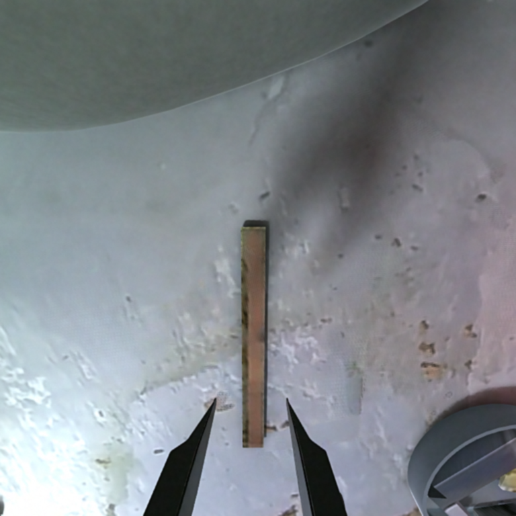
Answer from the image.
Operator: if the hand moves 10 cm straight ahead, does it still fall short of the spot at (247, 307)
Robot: No
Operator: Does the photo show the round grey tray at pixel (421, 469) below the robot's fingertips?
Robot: Yes
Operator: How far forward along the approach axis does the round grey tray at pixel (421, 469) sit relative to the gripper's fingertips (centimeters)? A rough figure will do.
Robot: 6 cm
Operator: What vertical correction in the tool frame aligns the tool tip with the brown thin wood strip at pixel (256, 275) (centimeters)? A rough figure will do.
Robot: Up 7 cm
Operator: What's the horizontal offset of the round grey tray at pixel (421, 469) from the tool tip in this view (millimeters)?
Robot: Right 177 mm
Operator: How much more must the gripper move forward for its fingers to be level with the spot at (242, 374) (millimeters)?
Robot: 60 mm
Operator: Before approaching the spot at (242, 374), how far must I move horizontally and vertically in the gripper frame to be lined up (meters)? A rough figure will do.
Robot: Left 0.01 m; down 0.03 m
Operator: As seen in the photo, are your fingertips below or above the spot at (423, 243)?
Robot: Below
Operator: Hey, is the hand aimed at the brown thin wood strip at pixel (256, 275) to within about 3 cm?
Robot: No
